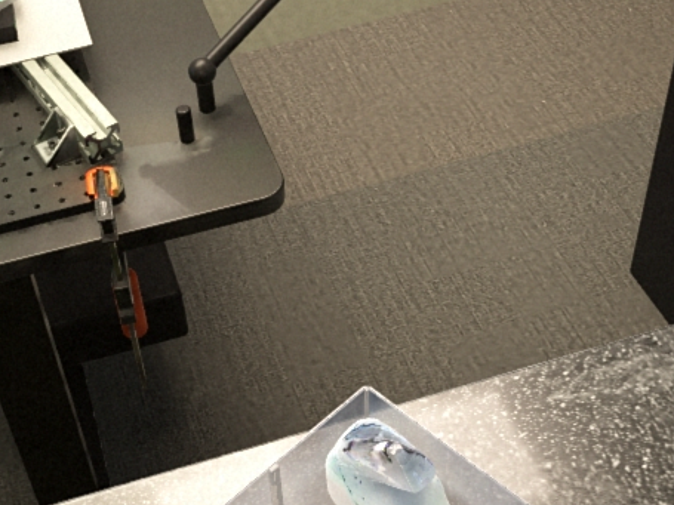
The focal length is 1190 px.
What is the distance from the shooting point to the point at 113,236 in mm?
1096

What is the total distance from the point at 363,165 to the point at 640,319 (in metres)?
0.602

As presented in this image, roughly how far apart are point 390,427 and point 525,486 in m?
0.184

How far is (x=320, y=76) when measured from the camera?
2.525m

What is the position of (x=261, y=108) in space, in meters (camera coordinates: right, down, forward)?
(-0.157, -0.297, 2.456)

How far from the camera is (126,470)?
184.0 cm

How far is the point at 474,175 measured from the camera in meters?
2.293

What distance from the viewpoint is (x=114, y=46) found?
134.1 cm

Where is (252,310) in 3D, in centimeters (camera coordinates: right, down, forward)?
(-14.7, 10.1, 206.8)

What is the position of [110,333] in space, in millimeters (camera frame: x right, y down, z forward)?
(-336, 121, 1741)

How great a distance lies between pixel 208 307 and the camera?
6.809 ft

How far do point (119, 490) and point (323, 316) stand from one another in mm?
1255

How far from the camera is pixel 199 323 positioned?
2.050 m

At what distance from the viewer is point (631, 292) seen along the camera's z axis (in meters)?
2.076

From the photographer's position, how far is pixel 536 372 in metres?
0.872
